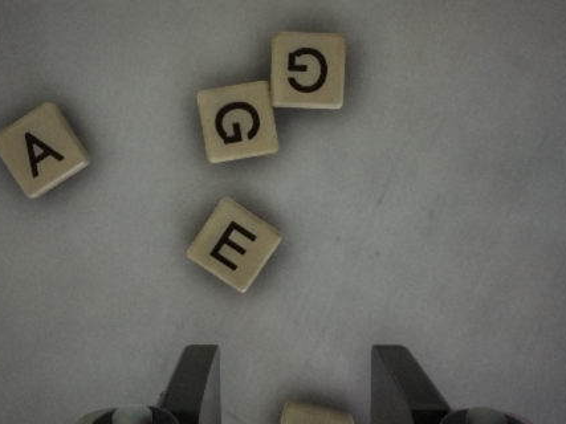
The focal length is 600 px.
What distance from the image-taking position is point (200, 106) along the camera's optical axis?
0.157 metres

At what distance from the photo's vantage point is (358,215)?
16.5cm

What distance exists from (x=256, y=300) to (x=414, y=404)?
0.268 ft

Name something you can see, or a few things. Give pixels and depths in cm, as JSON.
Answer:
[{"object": "tile", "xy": [53, 153], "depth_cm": 15.9}]

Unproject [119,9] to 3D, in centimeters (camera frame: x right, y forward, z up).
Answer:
(-4.4, 16.1, 5.4)

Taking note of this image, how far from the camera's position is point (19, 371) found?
16.8 centimetres

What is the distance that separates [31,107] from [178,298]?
66 millimetres

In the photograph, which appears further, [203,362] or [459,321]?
[459,321]

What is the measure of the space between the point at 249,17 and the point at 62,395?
0.117 m

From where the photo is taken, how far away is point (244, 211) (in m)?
0.160

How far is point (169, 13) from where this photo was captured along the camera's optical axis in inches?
6.33

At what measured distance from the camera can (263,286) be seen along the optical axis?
0.166 meters

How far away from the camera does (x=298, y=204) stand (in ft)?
0.540

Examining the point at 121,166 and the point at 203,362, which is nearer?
the point at 203,362

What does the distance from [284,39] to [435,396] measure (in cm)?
10.0

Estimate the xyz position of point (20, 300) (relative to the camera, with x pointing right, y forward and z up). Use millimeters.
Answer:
(-73, 167, -25)

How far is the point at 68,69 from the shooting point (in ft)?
0.531
